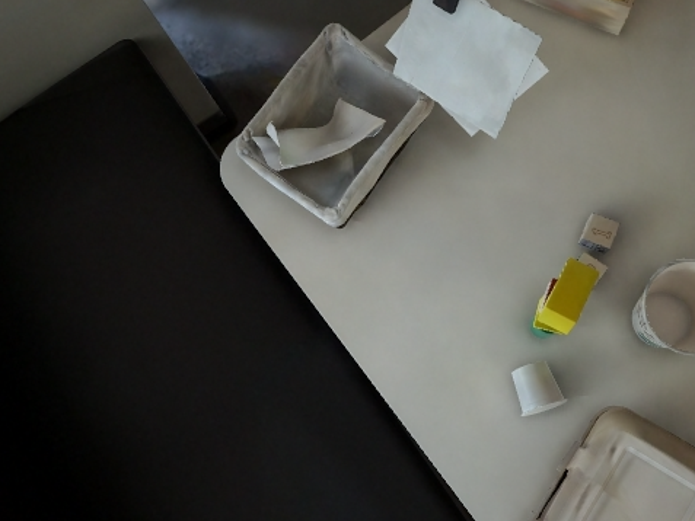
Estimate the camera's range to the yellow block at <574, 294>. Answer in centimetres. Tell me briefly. Maybe 67.5 cm.
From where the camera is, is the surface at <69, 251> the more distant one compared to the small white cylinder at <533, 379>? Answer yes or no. Yes
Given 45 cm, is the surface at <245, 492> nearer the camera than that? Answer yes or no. No
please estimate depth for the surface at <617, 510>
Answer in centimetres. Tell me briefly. I'd say 72.3 cm.
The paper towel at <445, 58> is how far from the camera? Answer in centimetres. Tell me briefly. Looks like 71.6 cm.
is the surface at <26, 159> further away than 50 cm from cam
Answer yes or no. Yes
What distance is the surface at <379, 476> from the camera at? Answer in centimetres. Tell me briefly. About 107.7 cm from the camera.
